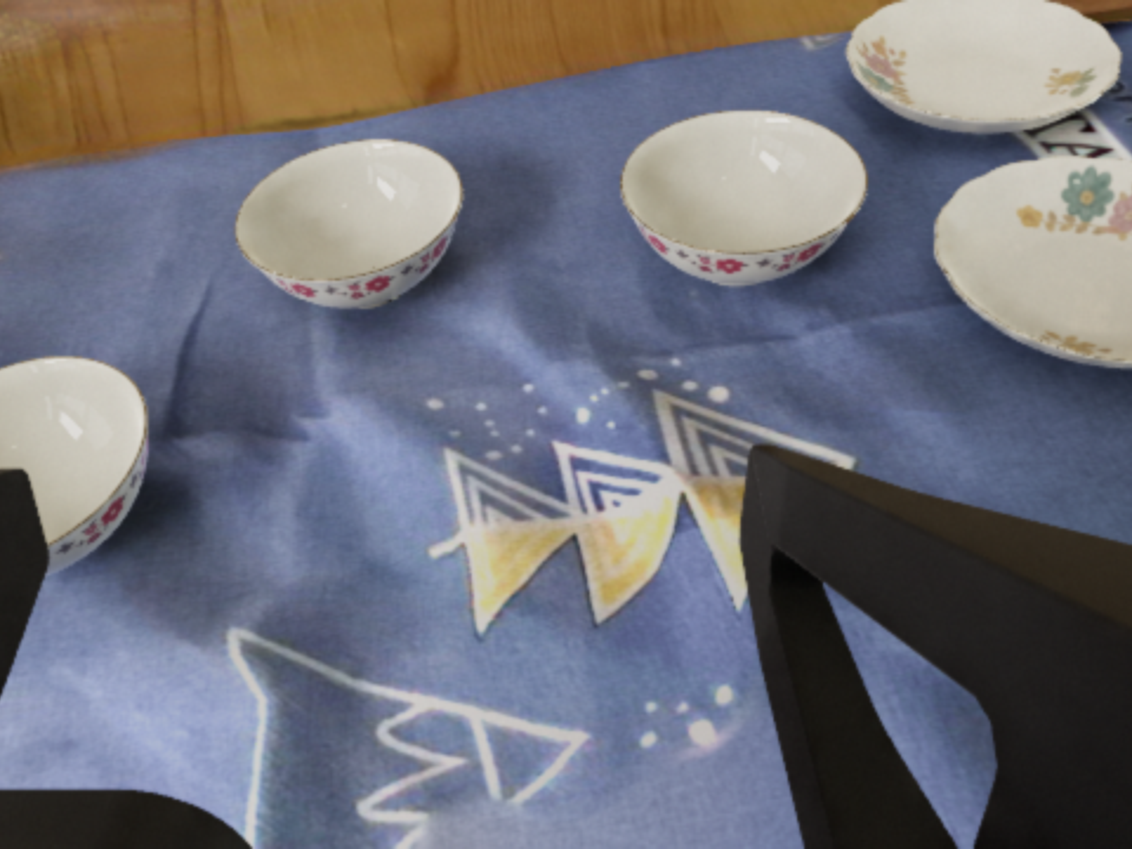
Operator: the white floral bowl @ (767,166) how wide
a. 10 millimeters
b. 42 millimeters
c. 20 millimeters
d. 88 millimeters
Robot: d
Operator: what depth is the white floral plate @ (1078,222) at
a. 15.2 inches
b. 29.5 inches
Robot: a
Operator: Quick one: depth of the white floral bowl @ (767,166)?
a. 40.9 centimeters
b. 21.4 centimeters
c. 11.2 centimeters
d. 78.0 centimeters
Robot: a
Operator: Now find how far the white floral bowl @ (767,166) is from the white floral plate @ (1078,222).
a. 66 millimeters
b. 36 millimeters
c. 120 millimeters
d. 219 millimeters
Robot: c
